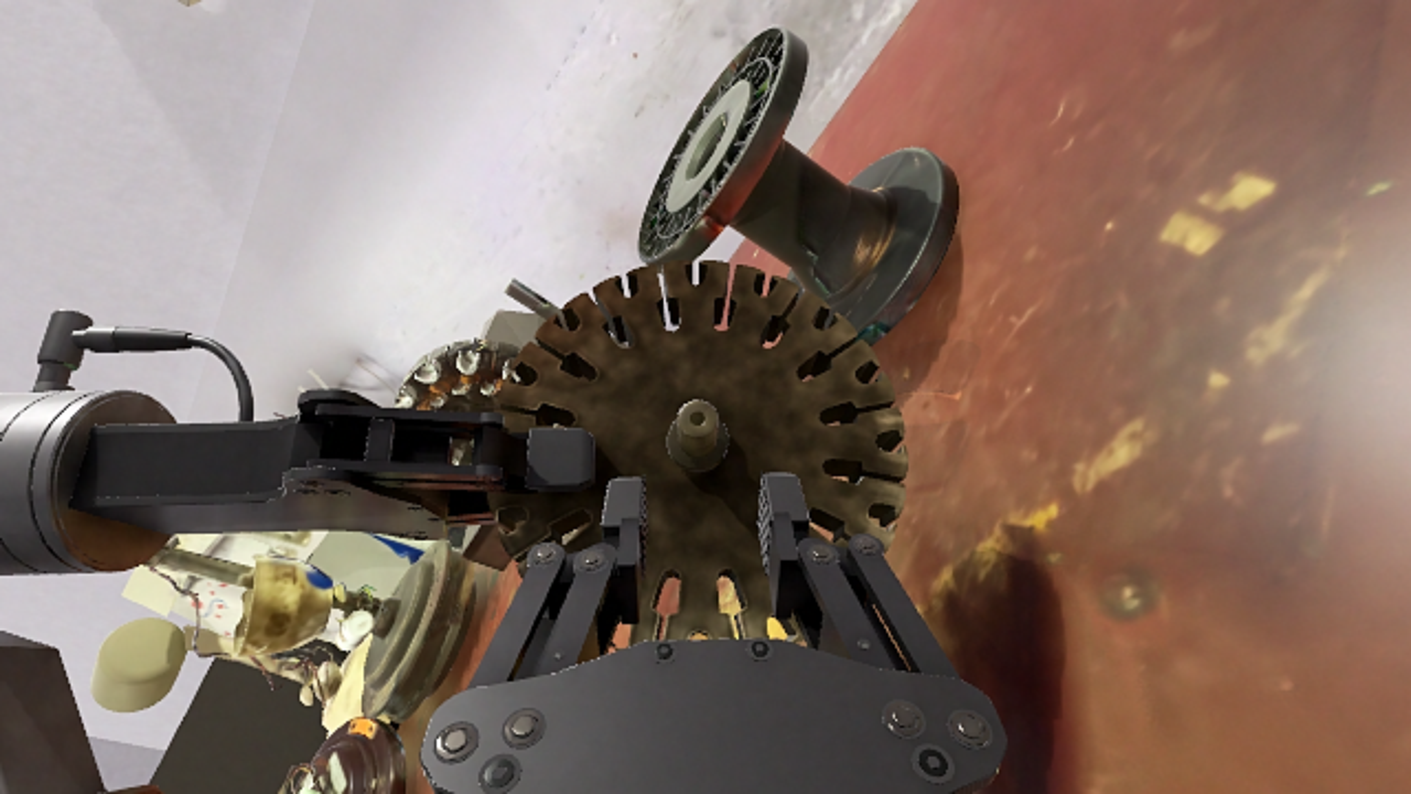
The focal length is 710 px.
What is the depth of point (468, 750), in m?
0.11
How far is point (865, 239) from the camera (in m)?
0.39
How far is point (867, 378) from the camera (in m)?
0.24
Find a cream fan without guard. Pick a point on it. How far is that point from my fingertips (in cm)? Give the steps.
Where the fingertips would meet: pixel (702, 495), depth ≈ 17.6 cm
Cream fan without guard: pixel (151, 647), depth ≈ 92.0 cm
Forward = object depth - fingertip depth = 92.0 - 17.6 = 74.4 cm
Right of the fingertips ≈ -71.9 cm
Down from the fingertips ≈ 30.1 cm
Distance = √(forward² + right² + down²) = √(74.4² + (-71.9)² + 30.1²) = 107.8 cm
